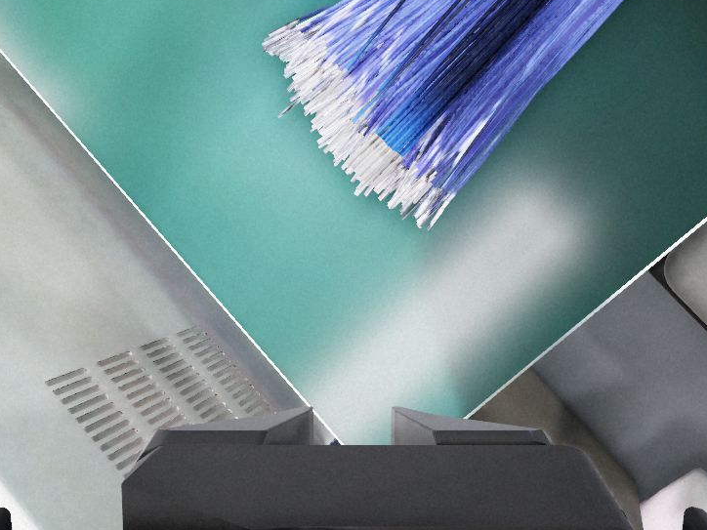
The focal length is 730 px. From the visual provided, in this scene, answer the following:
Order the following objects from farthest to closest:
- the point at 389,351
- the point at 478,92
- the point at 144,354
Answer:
the point at 144,354 > the point at 389,351 > the point at 478,92

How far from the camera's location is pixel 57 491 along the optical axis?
31.4 centimetres

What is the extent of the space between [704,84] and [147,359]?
1.045 feet

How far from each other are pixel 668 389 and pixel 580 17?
0.919 metres

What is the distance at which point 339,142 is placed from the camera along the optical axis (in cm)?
31.1

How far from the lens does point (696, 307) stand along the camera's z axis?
89.1 centimetres

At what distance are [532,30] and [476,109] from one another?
37 millimetres

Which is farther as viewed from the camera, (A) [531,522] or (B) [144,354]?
(B) [144,354]

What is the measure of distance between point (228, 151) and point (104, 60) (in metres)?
0.080

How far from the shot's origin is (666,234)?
0.954 feet

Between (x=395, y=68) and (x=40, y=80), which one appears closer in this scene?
(x=395, y=68)

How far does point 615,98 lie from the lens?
29.2 cm

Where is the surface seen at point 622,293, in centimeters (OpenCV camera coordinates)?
(39.8, 4.2, 108.1)

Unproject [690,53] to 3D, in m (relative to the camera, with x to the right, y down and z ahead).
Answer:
(0.130, -0.082, 0.282)

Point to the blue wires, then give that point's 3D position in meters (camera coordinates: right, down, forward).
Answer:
(344, 6), at (-0.004, -0.112, 0.318)

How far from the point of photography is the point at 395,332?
1.079 ft

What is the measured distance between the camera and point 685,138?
0.285 metres

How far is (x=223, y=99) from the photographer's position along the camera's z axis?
343 millimetres
